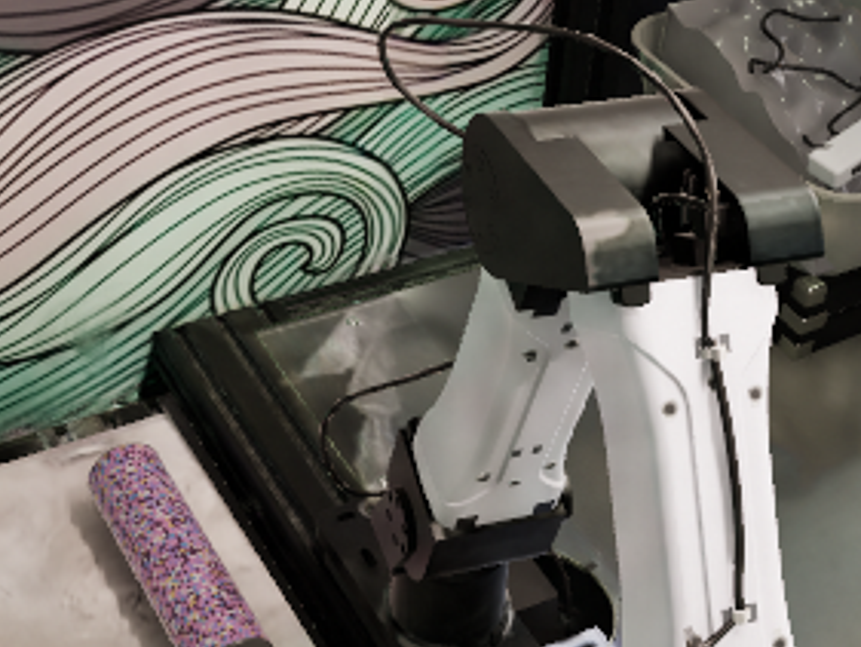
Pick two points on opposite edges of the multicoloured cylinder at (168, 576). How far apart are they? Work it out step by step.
True size ~ 4.3 cm
Endpoints: (144, 591), (214, 549)
Size in the image = sqrt((214 - 144)**2 + (591 - 549)**2) = 82 px
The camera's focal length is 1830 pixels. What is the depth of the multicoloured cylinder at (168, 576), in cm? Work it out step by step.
Depth = focal length * true size / size in the image = 1830 * 4.3 / 82 = 96.0 cm
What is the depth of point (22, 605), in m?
1.015
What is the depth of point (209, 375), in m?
1.183
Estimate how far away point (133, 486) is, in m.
1.032
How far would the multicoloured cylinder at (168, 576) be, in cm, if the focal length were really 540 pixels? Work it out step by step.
Depth = focal length * true size / size in the image = 540 * 4.3 / 82 = 28.3 cm
